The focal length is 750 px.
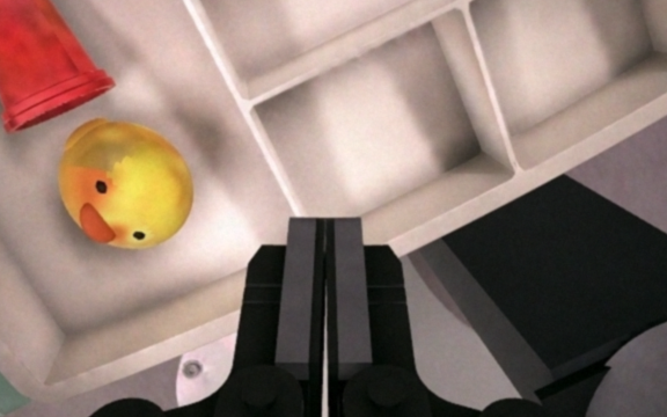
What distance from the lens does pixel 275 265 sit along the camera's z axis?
0.133 m

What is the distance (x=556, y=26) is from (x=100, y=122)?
13.3 cm

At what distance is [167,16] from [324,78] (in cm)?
4.7

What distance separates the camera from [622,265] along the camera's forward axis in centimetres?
55.8

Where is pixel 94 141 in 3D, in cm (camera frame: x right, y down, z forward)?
(-6.0, -1.7, 18.6)

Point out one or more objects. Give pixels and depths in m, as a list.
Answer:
- red cup (17, 15): 0.180 m
- yellow duck toy (133, 210): 0.183 m

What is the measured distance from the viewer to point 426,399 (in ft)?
0.343

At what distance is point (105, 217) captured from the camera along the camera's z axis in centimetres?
18.5

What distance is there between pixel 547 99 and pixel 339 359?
0.469 feet

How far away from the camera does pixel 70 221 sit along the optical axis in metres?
0.218

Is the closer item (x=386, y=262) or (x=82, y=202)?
(x=386, y=262)

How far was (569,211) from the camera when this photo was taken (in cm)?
67.1

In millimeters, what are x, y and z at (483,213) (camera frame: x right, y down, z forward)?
(41, 1, 205)

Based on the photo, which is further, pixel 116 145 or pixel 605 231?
pixel 605 231

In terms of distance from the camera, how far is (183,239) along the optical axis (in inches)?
8.82

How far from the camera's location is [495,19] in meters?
0.217

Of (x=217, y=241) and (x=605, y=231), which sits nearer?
(x=217, y=241)

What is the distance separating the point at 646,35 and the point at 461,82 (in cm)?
6.1
